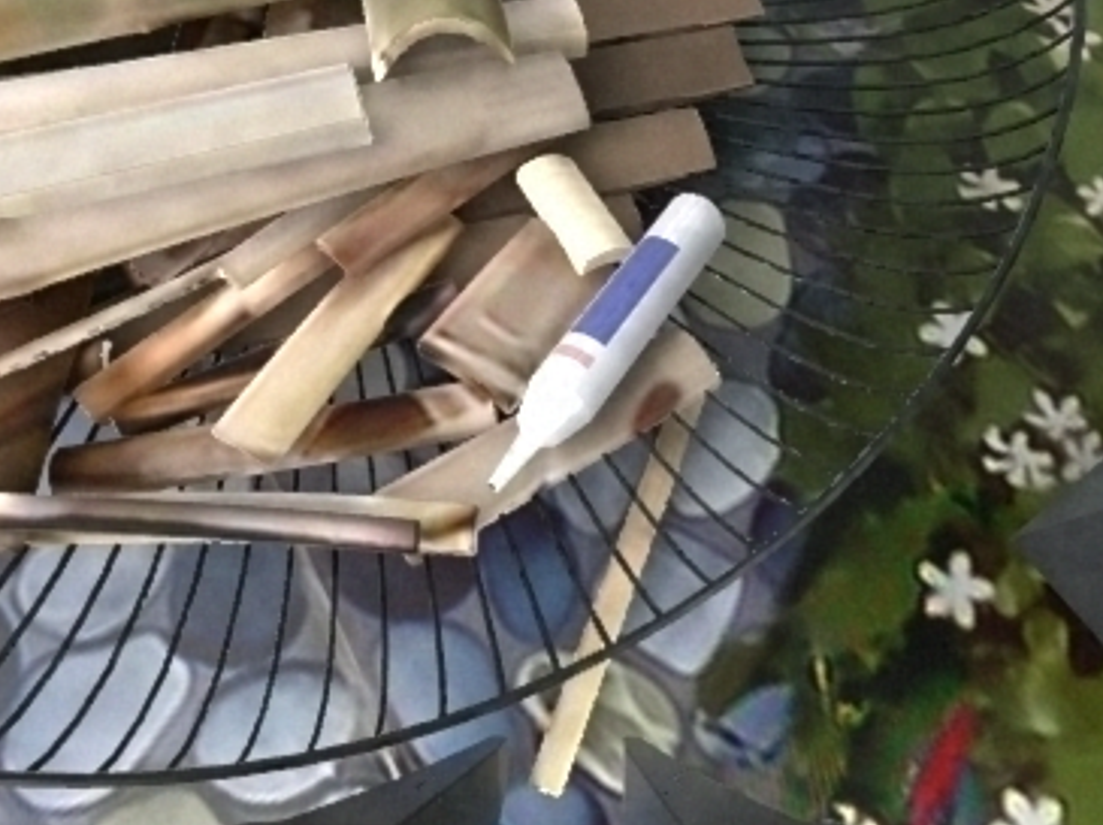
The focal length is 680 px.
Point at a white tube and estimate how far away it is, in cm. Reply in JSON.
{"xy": [584, 391], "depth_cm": 16.4}
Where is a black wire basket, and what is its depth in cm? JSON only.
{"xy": [34, 775], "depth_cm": 12.8}
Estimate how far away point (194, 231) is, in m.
0.18
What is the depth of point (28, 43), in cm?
18.7
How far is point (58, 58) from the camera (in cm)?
21.4
